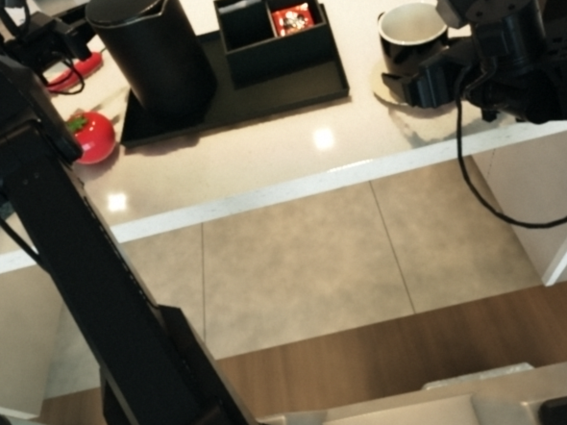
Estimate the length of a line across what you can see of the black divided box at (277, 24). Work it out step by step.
Actual size ~ 16.4 cm
Edge pixels: (222, 42), (321, 11)
Size in pixels = sqrt((321 - 222)**2 + (42 - 11)**2) = 104 px
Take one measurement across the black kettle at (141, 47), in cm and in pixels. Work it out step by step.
Actual size ~ 11.9 cm
Edge pixels: (113, 61), (191, 24)
Size in pixels = sqrt((191 - 113)**2 + (61 - 24)**2) = 86 px
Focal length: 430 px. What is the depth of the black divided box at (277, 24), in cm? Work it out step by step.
Depth = focal length * actual size / size in pixels = 430 * 16.4 / 104 = 67.8 cm
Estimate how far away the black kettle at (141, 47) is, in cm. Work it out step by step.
Depth = focal length * actual size / size in pixels = 430 * 11.9 / 86 = 59.5 cm
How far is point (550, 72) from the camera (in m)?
0.38
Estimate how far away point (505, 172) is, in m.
1.14
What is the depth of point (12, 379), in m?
1.16
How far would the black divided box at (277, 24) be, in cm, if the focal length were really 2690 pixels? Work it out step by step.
Depth = focal length * actual size / size in pixels = 2690 * 16.4 / 104 = 424.2 cm
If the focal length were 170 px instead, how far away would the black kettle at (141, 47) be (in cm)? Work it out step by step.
Depth = focal length * actual size / size in pixels = 170 * 11.9 / 86 = 23.5 cm
